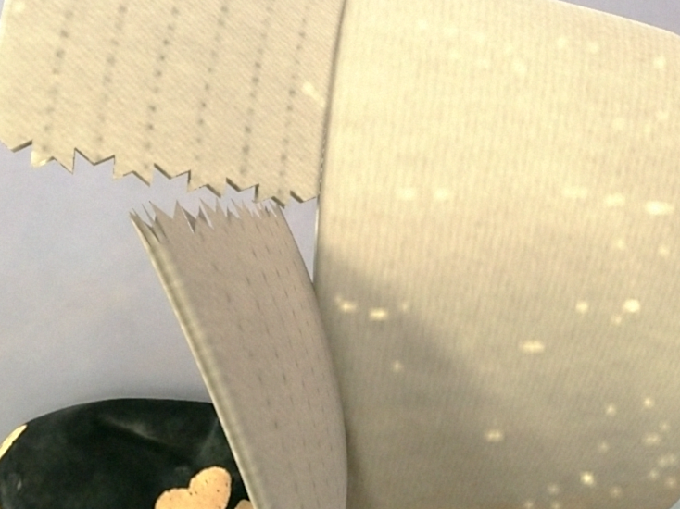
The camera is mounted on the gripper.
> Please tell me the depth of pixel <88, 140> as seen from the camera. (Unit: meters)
0.086 m.
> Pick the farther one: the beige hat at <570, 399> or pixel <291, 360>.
The beige hat at <570, 399>.
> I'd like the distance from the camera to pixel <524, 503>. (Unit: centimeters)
Close to 11.7 cm.
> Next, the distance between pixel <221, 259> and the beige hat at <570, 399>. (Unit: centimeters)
About 7.8 cm apart.
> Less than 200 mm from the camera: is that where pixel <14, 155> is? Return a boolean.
false
